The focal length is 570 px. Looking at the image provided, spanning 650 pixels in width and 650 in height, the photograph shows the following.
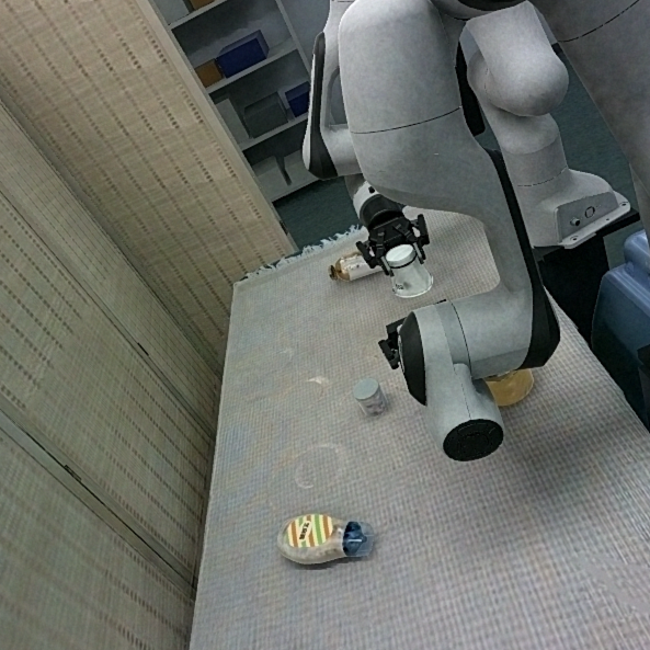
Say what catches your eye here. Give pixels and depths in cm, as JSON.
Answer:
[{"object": "sauce bottle", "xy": [293, 539], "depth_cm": 83.7}]

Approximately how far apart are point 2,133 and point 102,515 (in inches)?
36.85

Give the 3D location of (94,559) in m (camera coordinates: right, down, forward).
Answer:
(-0.339, 0.346, 0.869)

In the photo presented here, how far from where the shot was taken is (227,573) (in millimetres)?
894

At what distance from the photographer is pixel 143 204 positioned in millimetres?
1676

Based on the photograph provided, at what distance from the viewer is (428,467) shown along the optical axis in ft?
2.871

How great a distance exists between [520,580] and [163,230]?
4.578 ft

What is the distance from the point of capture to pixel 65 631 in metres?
0.747

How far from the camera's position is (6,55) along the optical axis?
4.730 ft

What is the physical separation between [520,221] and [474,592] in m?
0.454

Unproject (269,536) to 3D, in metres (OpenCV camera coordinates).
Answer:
(-0.087, 0.333, 0.913)

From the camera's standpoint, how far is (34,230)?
115.1 cm

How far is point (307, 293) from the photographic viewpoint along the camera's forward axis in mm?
1460

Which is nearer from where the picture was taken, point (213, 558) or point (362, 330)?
point (213, 558)

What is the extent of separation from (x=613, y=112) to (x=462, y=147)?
166 mm

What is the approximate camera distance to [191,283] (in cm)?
183.8

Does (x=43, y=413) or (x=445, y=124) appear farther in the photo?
(x=43, y=413)
